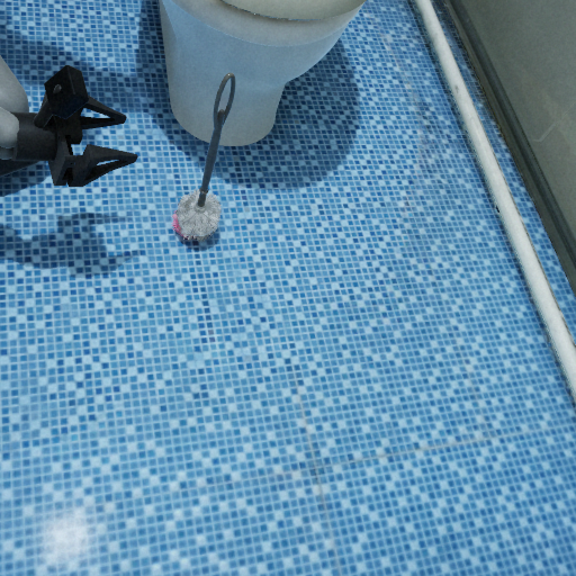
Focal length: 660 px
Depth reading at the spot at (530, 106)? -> 4.6 ft, roughly.
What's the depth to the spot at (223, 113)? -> That's 2.8 ft.
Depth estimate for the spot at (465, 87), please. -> The camera is 4.5 ft from the spot at (465, 87).
